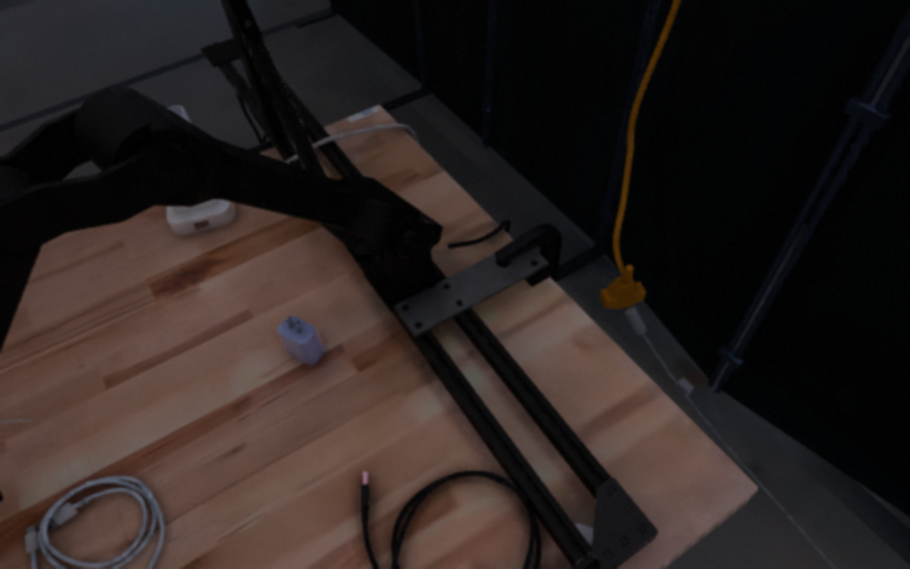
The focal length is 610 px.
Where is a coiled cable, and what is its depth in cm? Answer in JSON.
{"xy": [54, 514], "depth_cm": 58.4}
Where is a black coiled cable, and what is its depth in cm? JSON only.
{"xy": [397, 549], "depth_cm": 54.6}
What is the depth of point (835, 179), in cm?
97.8
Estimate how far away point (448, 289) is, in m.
0.72
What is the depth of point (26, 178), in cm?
37.9
